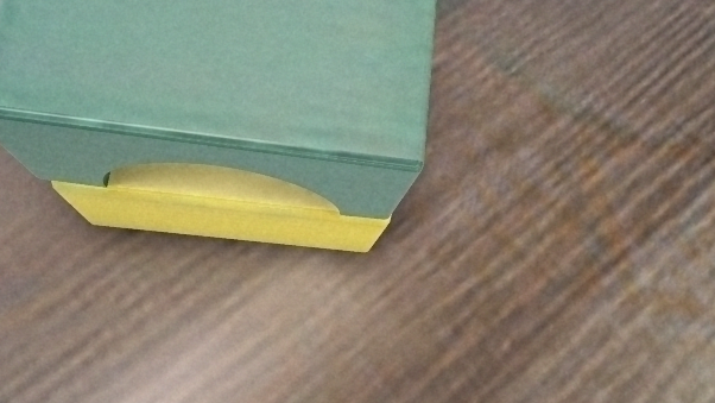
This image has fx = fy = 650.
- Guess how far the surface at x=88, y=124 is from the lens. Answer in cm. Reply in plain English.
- The depth of the surface at x=88, y=124 is 8.5 cm.
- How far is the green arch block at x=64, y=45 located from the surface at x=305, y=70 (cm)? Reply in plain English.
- As the crow flies, the green arch block at x=64, y=45 to the surface at x=305, y=70 is 3.2 cm.
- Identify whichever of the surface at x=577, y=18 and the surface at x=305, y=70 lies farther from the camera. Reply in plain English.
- In terms of distance to the camera, between the surface at x=577, y=18 and the surface at x=305, y=70 the larger belongs to the surface at x=577, y=18.
